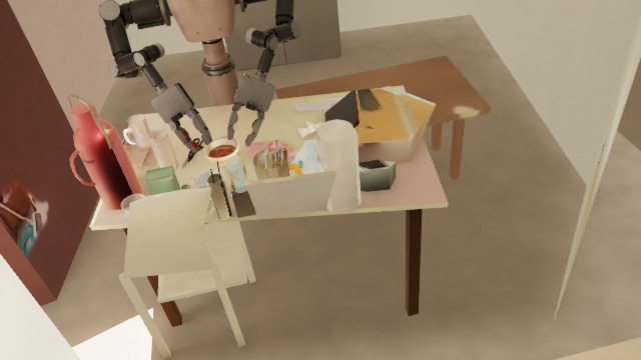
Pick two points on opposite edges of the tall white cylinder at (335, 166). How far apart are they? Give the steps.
Physical size: about 13.2 cm
Opposite edges: (319, 168), (358, 165)
Size in the image = sqrt((358 - 319)^2 + (168 - 165)^2) = 39 px
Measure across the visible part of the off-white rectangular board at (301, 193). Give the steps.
Physical size: about 26.8 cm
Opposite edges: (251, 200), (331, 190)
Size in the image = sqrt((331 - 251)^2 + (200 - 190)^2) = 81 px
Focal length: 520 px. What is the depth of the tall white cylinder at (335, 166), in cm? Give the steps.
Depth = focal length * physical size / size in the image = 520 * 13.2 / 39 = 176.0 cm
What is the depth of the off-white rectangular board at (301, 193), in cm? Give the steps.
Depth = focal length * physical size / size in the image = 520 * 26.8 / 81 = 172.0 cm
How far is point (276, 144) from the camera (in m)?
2.19
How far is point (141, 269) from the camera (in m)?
1.97
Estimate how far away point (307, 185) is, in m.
1.68
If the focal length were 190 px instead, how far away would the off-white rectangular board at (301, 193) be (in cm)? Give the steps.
Depth = focal length * physical size / size in the image = 190 * 26.8 / 81 = 62.9 cm
